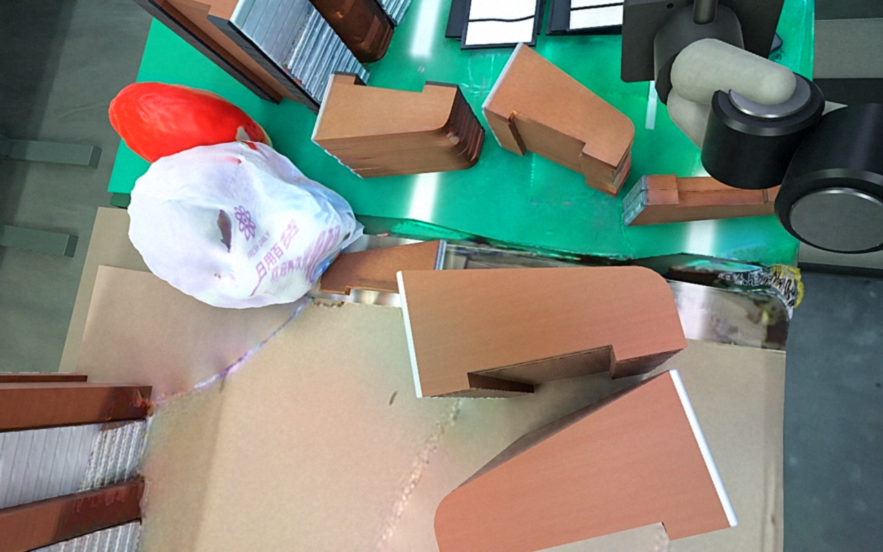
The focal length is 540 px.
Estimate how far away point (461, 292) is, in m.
0.325
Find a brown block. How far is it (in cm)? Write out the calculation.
Pixel: (465, 337)
Edges: (406, 335), (671, 291)
Span in pixels = √((671 - 406)² + (335 - 291)²) = 269 px
True span ≈ 15.4 cm
Distance from the camera = focal length × true span / span in pixels = 540 × 15.4 / 269 = 30.9 cm
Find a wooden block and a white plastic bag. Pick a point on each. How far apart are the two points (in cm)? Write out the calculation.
Wooden block: at (569, 112), depth ≈ 53.4 cm
White plastic bag: at (223, 193), depth ≈ 58.5 cm
Offset across the image ≈ 37.1 cm
Depth offset = 58.5 - 53.4 = 5.1 cm
Straight-line distance = √(offset across the image² + depth offset²) = √(37.1² + 5.1²) = 37.4 cm
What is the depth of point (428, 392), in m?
0.321
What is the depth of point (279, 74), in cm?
61.5
